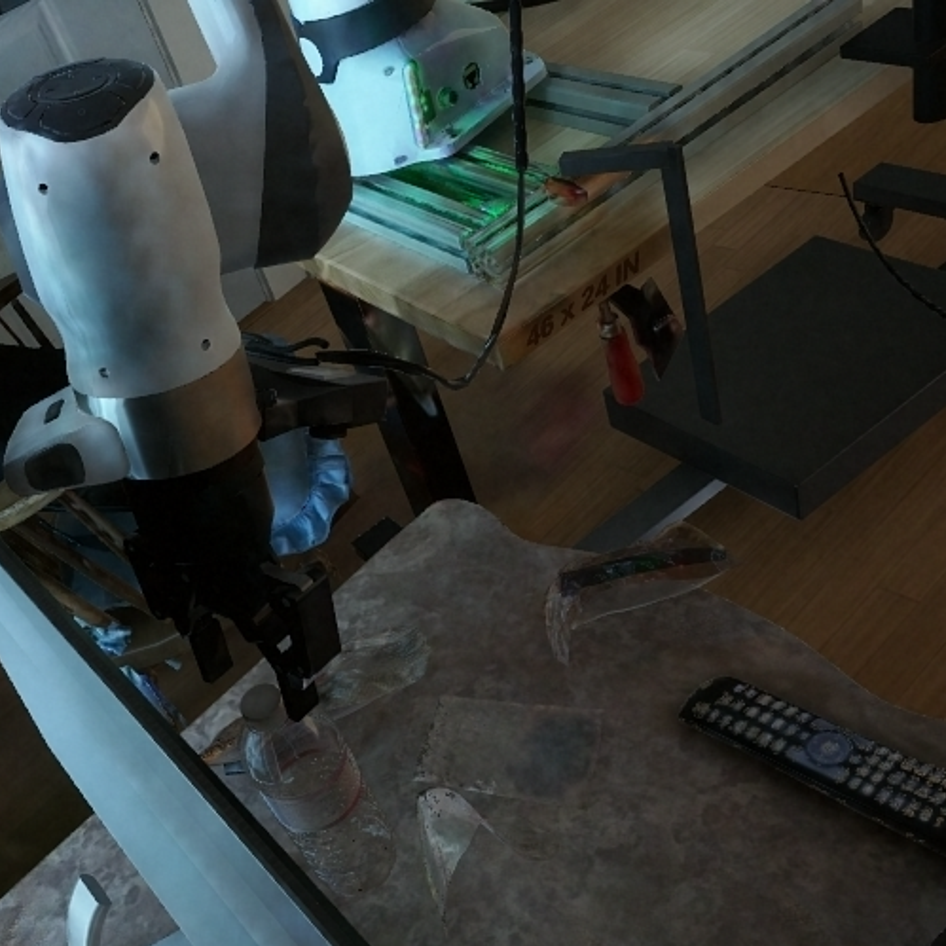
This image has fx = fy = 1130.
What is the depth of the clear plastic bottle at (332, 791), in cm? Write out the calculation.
Actual size ≈ 6.4 cm
Edges: (278, 822), (363, 774)
Apparent size = √((363 − 278)² + (822 − 774)²) = 98 px
Depth = focal length × actual size ÷ apparent size = 1130 × 6.4 ÷ 98 = 73.8 cm
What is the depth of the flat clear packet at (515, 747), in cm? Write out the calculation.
Actual size ≈ 13.1 cm
Edges: (424, 734), (596, 760)
Apparent size = √((596 − 424)² + (760 − 734)²) = 174 px
Depth = focal length × actual size ÷ apparent size = 1130 × 13.1 ÷ 174 = 85.1 cm
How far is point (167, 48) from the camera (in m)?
2.166
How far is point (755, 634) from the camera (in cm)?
82.9
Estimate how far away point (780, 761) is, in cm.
73.1
